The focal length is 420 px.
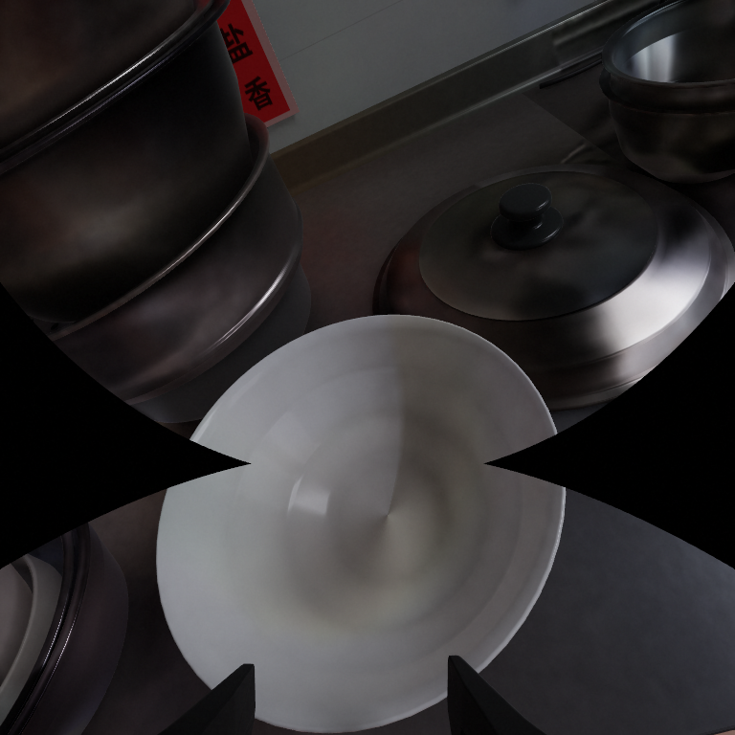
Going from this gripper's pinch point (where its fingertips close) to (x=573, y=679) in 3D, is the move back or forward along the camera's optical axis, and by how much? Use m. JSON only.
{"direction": "forward", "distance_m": 0.095}

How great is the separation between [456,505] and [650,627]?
105 millimetres

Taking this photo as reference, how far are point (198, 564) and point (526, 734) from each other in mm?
187

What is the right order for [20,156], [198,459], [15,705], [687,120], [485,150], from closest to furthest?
[198,459], [20,156], [15,705], [687,120], [485,150]

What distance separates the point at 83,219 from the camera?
0.21m

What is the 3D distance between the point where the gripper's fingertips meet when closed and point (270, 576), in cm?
14.3

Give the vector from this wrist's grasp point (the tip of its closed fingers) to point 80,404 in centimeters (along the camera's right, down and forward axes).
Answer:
(-0.6, -7.9, -9.1)

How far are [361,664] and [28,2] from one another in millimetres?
298

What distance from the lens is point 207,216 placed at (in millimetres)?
263

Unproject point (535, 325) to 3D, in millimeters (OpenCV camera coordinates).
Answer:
(114, -28, 287)

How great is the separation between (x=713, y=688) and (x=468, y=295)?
24.7 cm

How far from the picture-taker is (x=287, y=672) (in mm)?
177

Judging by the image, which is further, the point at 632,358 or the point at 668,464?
the point at 632,358

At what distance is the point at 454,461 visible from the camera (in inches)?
10.30

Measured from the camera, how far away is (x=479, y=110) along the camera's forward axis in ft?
1.81

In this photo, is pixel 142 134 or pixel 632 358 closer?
pixel 142 134

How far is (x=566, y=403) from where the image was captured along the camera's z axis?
0.28 metres

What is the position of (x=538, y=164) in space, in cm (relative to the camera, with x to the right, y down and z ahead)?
(18.0, -21.4, 44.5)

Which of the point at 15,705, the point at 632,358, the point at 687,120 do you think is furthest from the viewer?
the point at 687,120

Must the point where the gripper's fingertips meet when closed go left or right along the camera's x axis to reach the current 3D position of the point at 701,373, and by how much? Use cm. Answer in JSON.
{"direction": "right", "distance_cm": 1.6}

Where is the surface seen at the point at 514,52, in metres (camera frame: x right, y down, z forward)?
(0.180, -0.385, 0.517)

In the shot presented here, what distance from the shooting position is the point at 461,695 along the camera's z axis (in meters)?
0.09

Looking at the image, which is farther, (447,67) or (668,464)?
(447,67)

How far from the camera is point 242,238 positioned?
0.891 feet

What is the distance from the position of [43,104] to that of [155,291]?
3.71 inches

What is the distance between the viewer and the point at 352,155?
0.57 meters

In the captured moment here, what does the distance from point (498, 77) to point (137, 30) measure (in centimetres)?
48.1
